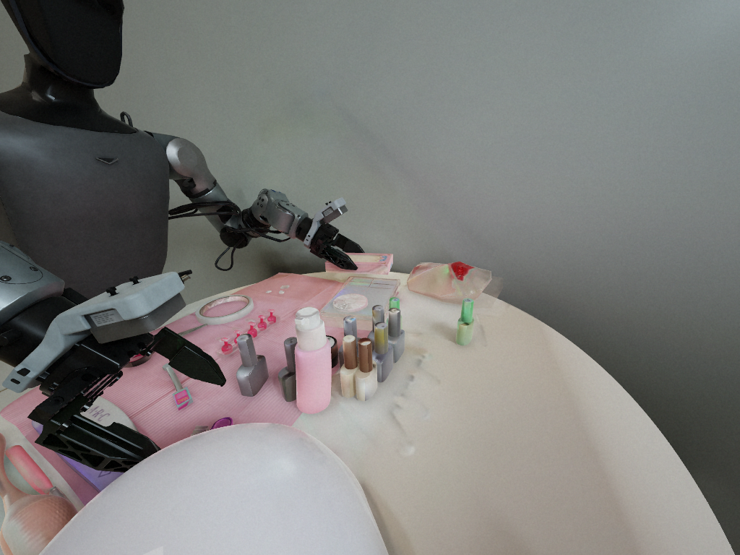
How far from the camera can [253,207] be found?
0.574m

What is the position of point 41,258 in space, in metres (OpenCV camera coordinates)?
(-0.441, -0.026, 0.367)

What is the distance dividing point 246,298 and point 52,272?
0.256 metres

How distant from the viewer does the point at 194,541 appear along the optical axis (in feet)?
0.351

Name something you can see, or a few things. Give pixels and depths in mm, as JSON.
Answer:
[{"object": "pink bottle", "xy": [317, 372], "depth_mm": 268}, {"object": "grey polish bottle", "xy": [247, 387], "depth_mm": 308}, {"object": "pink box", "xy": [365, 266], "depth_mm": 519}, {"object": "clear plastic bag", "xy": [439, 280], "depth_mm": 517}, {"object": "cream polish bottle", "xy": [369, 386], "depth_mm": 299}]

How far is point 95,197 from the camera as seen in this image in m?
0.378

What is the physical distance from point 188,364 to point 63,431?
10.0 centimetres

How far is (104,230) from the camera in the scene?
40.4 cm

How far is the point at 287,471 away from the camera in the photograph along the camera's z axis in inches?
5.71

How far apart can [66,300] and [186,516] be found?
191 mm

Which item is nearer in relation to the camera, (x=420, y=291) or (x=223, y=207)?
(x=420, y=291)

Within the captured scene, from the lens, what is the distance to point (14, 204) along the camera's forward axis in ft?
1.078

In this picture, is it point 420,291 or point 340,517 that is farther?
point 420,291

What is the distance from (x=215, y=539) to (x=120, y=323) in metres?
0.142

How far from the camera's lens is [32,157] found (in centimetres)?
32.4

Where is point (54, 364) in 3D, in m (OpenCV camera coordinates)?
(-0.210, 0.058, 0.183)

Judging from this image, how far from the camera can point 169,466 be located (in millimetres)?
135

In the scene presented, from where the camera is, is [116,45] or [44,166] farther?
[116,45]
